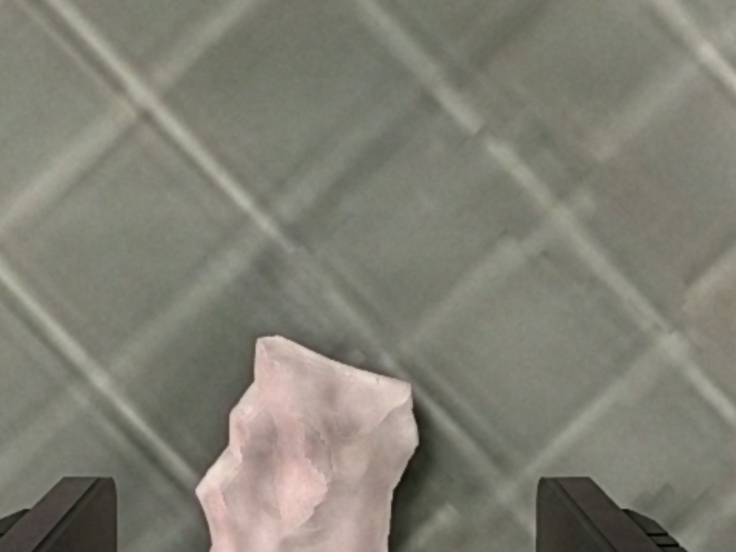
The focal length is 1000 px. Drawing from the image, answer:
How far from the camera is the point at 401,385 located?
203 mm

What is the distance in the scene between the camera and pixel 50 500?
13.0cm

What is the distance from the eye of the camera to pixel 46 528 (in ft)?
0.391

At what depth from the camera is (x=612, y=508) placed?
0.130 meters

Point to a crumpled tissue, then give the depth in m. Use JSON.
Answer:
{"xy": [314, 422], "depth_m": 0.187}

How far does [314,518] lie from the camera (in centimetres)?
18.6

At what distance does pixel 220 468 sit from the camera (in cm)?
19.4

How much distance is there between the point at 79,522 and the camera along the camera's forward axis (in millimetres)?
125

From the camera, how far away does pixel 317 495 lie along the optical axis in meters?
0.185
